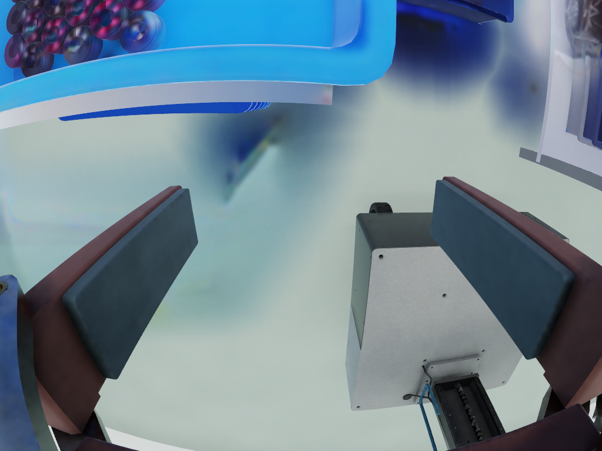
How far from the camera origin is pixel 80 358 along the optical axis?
0.040m

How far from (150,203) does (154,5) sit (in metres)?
0.196

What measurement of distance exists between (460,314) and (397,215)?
11.59 inches

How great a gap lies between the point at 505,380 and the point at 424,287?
1.965ft

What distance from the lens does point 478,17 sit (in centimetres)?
66.5

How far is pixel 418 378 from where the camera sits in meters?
0.751

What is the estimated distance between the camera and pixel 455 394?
683 millimetres

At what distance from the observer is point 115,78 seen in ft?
0.421

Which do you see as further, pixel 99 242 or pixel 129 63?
pixel 129 63

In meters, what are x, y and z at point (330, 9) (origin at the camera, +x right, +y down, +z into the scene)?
(0.021, -0.155, 0.183)

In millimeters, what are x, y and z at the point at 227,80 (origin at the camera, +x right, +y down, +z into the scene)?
(-36, -70, 134)

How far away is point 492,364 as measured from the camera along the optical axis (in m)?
0.748

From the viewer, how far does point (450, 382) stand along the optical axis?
68.8 cm

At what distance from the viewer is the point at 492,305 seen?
5.9 centimetres

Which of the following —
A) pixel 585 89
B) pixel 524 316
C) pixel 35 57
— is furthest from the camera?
pixel 585 89

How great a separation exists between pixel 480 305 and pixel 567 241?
0.978 feet

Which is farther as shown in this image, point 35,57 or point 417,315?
point 417,315

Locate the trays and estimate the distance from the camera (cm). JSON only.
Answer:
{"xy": [581, 60], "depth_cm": 58.4}

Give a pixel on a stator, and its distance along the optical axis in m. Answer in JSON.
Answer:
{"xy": [148, 36], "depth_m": 0.174}
